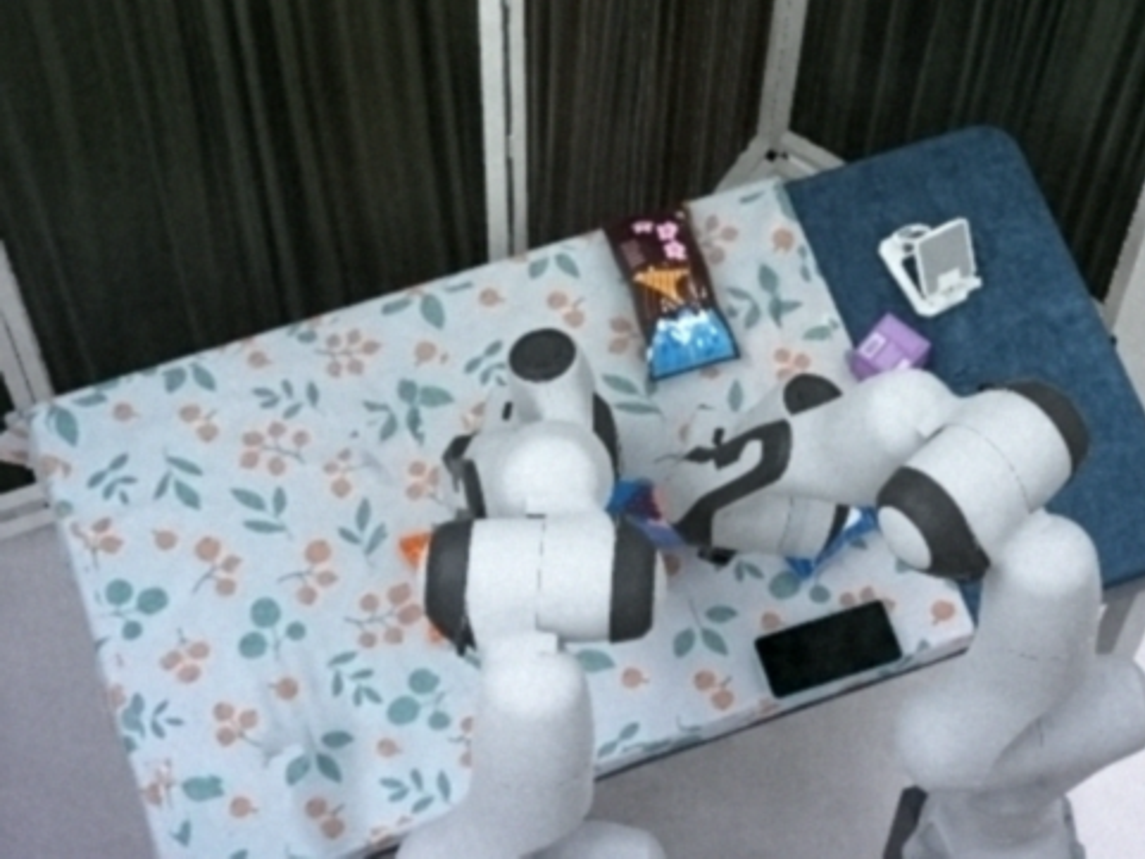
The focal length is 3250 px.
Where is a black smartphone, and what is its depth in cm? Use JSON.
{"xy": [848, 653], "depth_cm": 350.2}
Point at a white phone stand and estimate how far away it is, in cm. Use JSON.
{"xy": [948, 270], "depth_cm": 370.2}
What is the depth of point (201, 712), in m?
3.440
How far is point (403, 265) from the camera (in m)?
3.816
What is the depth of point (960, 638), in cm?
353.4
